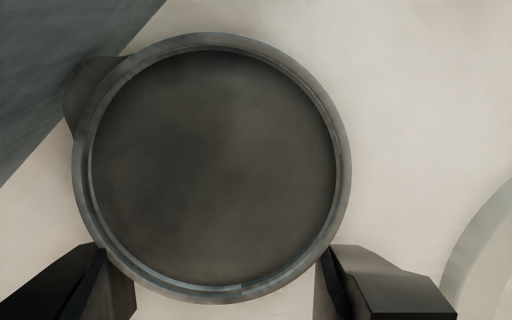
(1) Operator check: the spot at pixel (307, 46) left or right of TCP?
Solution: Right
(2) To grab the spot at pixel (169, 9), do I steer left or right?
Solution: Left
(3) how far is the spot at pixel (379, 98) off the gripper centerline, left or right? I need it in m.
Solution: Right: 0.045 metres
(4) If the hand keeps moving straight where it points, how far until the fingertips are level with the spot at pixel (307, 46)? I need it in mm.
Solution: 19 millimetres
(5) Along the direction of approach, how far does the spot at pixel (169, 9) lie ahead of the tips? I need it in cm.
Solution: 1.9 centimetres
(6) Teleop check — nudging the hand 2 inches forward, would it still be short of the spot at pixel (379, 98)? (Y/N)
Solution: N
